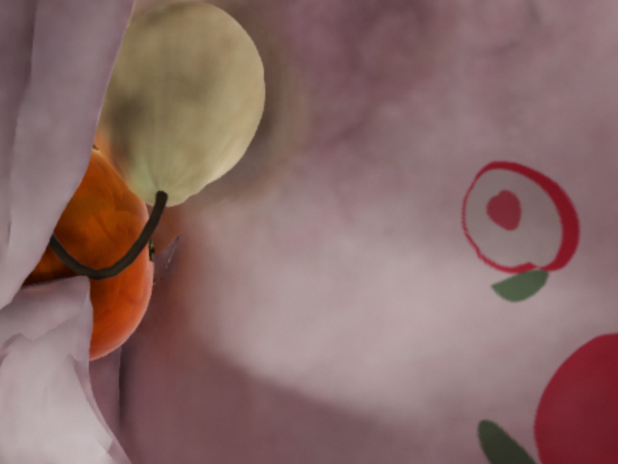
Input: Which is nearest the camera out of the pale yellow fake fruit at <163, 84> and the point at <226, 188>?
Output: The pale yellow fake fruit at <163, 84>
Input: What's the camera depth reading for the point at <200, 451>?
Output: 21.1 centimeters
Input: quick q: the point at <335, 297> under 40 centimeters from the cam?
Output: Yes
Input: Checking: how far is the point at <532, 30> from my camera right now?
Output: 21.1 centimeters
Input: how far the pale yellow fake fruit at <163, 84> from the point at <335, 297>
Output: 8.4 centimeters
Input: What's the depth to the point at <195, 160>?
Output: 18.1 centimeters
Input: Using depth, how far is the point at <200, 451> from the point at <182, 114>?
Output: 11.0 centimeters
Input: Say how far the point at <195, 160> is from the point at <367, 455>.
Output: 10.0 centimeters
